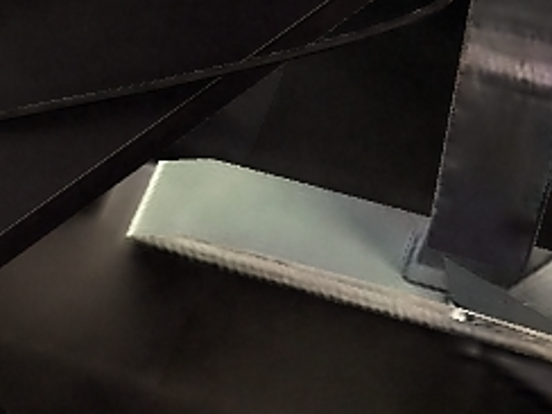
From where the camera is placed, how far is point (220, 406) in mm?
1305

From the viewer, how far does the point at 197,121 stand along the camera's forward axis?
585 mm

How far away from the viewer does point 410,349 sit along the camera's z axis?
52.69 inches

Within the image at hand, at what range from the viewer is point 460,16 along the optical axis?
5.057ft

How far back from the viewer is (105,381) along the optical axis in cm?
131.5
